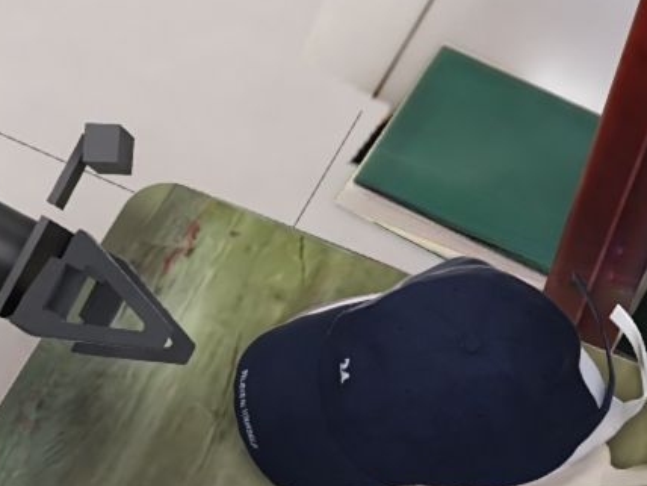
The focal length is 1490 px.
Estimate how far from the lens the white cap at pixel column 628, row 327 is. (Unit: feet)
About 4.4 ft.
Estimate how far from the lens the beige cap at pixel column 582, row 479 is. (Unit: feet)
About 4.1 ft.
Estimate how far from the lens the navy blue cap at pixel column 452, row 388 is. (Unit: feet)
About 3.7 ft.
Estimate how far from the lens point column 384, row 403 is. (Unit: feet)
About 3.9 ft.
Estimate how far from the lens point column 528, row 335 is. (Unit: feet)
About 3.8 ft.
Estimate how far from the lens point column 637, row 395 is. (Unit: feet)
About 4.3 ft.
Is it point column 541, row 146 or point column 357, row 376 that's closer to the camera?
Point column 357, row 376.
